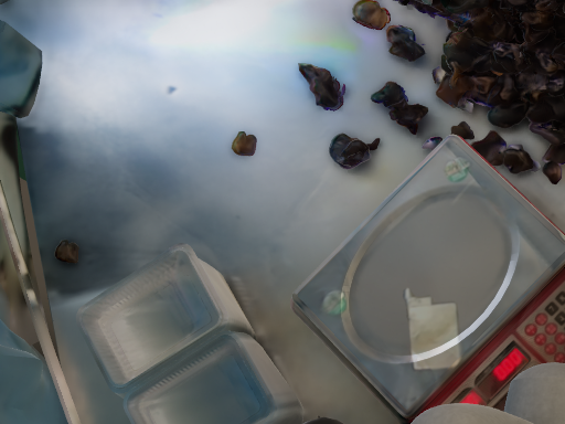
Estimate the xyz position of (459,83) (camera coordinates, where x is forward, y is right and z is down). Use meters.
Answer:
(2.214, 0.234, -0.170)

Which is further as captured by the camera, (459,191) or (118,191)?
(118,191)

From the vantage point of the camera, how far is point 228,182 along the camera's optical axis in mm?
2296

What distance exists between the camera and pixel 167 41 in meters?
2.382

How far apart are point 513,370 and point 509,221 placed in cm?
18.3

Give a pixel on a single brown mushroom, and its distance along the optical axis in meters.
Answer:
[248, 148], 2.295 meters

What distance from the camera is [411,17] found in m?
2.274

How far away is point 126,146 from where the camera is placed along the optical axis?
236.0cm

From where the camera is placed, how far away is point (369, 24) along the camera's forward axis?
7.498ft

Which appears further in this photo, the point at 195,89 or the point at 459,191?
the point at 195,89

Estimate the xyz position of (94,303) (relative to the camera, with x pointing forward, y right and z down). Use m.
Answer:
(2.152, -0.242, 0.117)

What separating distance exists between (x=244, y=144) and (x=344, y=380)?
14.14 inches

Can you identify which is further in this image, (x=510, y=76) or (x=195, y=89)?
(x=195, y=89)

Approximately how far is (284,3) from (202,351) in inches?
20.97

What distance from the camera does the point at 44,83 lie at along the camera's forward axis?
2.427m

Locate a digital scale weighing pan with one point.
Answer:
(414,251)

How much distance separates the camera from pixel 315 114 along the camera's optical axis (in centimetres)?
228.2

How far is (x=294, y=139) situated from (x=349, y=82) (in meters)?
0.108

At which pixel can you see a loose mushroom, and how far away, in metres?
(323,98), 2.272 metres

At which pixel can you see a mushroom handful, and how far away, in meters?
[541, 56], 2.139 meters

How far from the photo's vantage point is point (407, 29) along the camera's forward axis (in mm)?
2261
